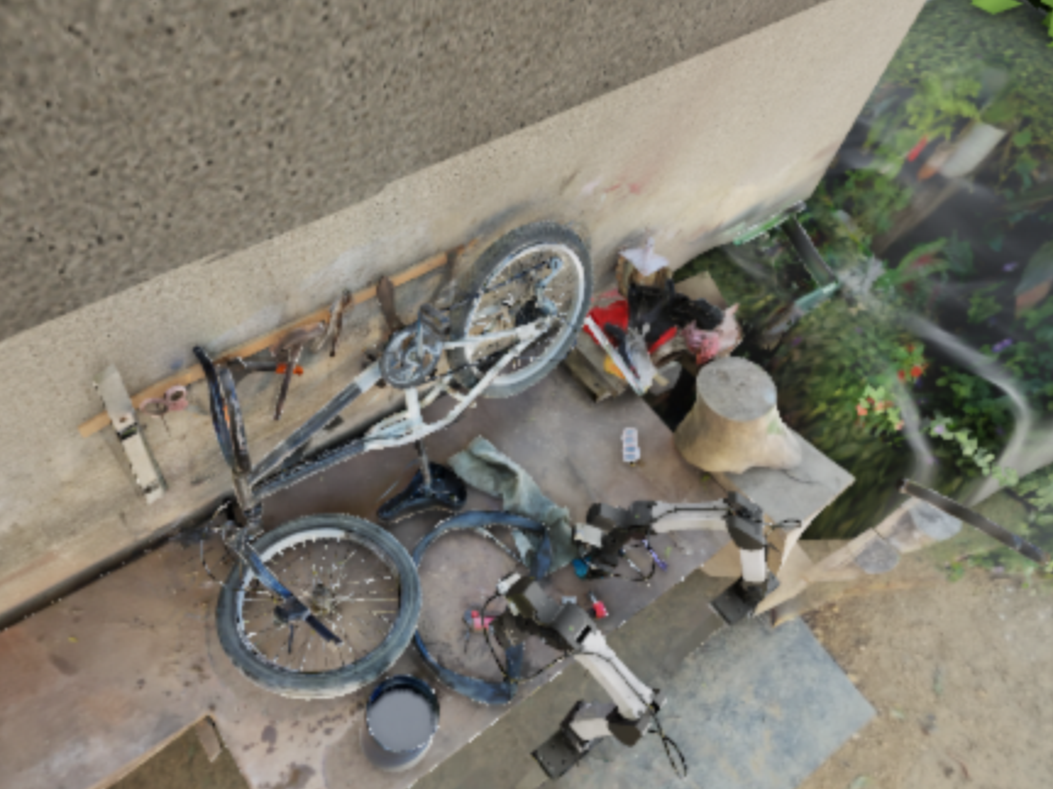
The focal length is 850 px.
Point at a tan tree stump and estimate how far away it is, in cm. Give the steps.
Position in the image: (736, 418)
Endpoints: (737, 357), (737, 473)
Size in pixels = 473 - 357 = 116 px
Actual size ≈ 33.4 cm
Depth = focal length * actual size / size in pixels = 850 * 33.4 / 116 = 244.7 cm
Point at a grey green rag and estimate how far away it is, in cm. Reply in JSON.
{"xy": [502, 475], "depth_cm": 238.6}
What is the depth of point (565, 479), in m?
2.425
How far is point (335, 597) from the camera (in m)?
2.146
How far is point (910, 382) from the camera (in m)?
3.167
